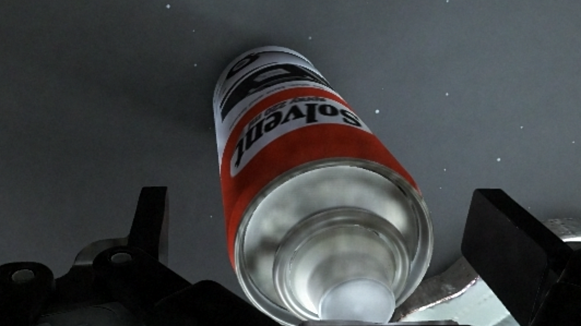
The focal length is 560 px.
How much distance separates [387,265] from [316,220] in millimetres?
19

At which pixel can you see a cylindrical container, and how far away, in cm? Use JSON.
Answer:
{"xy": [306, 229], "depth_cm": 12.8}

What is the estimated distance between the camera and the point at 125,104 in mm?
261

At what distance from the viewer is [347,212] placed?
12.9 centimetres

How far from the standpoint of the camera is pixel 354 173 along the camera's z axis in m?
0.137

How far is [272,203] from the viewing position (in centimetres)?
13.6

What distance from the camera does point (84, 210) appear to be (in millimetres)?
278

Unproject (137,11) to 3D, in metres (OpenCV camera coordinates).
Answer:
(-0.070, -0.068, 0.247)

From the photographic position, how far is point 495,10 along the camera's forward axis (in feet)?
0.901

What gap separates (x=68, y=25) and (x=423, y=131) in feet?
0.584

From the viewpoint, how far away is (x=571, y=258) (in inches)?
4.91

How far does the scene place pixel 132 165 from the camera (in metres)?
0.273

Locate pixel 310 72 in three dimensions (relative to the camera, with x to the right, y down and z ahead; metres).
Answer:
(0.006, -0.034, 0.220)

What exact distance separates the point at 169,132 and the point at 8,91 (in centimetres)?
7.9
